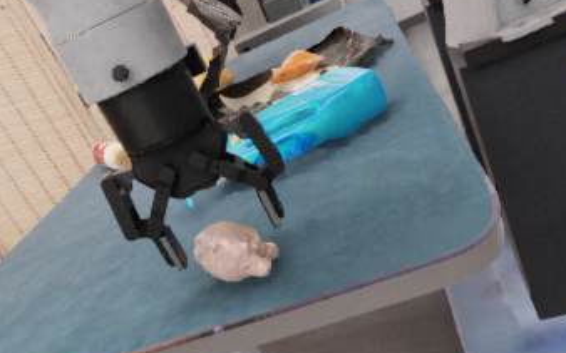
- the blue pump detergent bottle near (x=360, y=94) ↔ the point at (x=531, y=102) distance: 243 mm
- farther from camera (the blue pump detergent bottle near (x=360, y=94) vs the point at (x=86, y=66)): the blue pump detergent bottle near (x=360, y=94)
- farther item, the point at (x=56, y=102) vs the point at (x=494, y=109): the point at (x=56, y=102)
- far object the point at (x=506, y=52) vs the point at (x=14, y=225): the point at (x=14, y=225)
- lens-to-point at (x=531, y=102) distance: 749 mm
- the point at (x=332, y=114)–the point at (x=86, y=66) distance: 338 mm
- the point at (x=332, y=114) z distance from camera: 667 mm
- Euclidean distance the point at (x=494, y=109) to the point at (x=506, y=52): 80 mm
